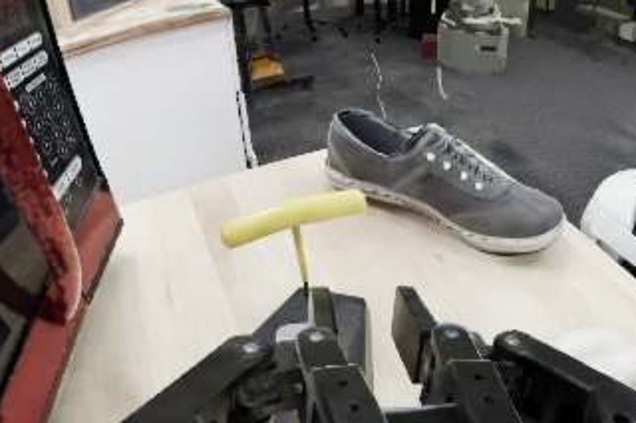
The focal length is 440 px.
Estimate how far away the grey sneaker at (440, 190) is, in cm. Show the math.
Real span ~ 7.9 cm
Edge pixels: (426, 228), (460, 143)
Span in pixels = sqrt((460 - 426)**2 + (228 - 143)**2) = 92 px
Distance from the camera = focal length * real span / span in pixels = 440 * 7.9 / 92 = 37.8 cm
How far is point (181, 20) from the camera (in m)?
1.32
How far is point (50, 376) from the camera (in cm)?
23.7
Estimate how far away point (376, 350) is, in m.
0.29
